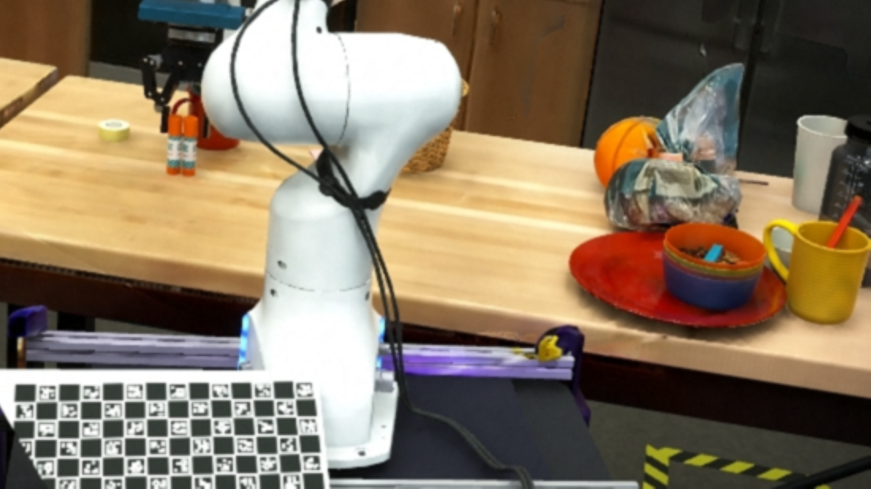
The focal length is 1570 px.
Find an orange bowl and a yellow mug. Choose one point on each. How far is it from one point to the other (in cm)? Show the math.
Orange bowl: pixel (756, 255), depth ≈ 190.3 cm
Yellow mug: pixel (819, 268), depth ≈ 184.3 cm
Offset in the image plane ≈ 6.1 cm
Depth offset = 190.3 − 184.3 = 6.0 cm
Straight-line distance = √(offset in the image plane² + depth offset²) = √(6.1² + 6.0²) = 8.6 cm
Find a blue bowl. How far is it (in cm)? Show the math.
Pixel: (700, 288)
Edges: (663, 277), (753, 292)
Apparent size = √((753 − 663)² + (292 − 277)²) = 91 px
True size ≈ 10.6 cm
Depth = focal length × true size ÷ apparent size = 1570 × 10.6 ÷ 91 = 182.9 cm
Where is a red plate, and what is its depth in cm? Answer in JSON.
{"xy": [615, 268], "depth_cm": 195.5}
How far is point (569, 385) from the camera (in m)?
1.803
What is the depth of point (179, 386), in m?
1.477
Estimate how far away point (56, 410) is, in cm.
144.0
